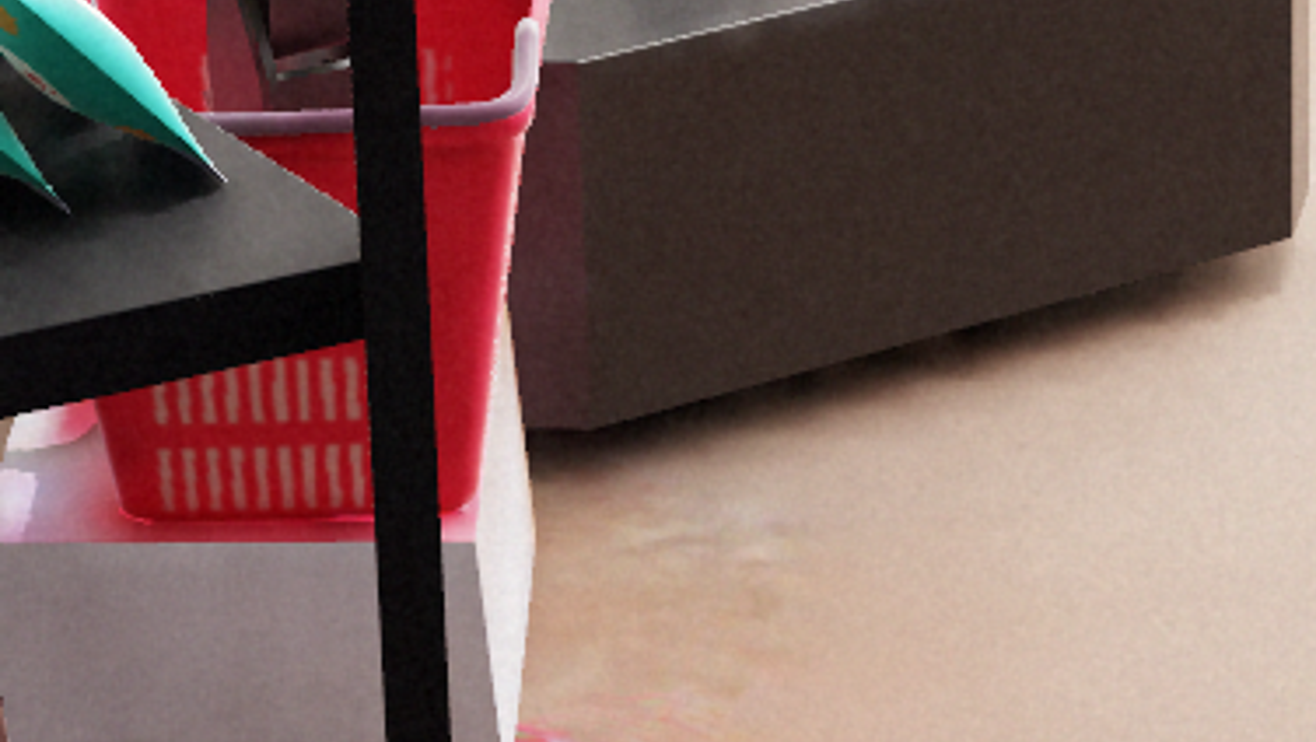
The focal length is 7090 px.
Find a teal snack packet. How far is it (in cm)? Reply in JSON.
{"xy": [113, 85], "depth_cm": 291.2}
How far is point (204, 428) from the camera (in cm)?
340.7
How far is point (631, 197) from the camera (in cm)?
379.3
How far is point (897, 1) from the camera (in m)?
3.86
